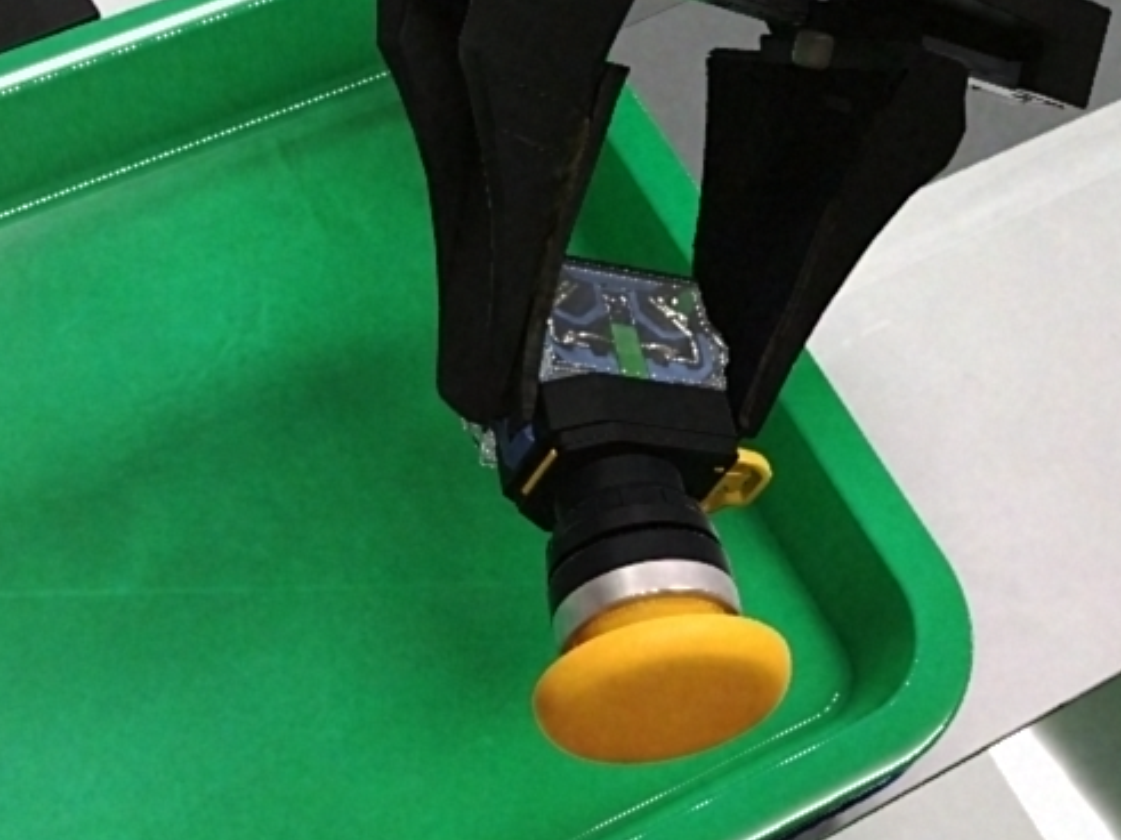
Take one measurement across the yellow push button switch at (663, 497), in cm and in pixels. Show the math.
True span ≈ 3.7 cm
Edges: (541, 527), (769, 471)
Span in pixels = √((769 - 541)² + (527 - 471)²) = 235 px
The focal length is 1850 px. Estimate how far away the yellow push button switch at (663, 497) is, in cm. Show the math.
Distance from the camera = focal length · true span / span in pixels = 1850 · 3.7 / 235 = 29.1 cm
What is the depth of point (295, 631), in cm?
41.4
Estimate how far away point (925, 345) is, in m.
0.488
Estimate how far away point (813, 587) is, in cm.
42.1
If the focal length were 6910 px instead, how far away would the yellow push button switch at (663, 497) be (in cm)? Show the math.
Distance from the camera = focal length · true span / span in pixels = 6910 · 3.7 / 235 = 108.8 cm
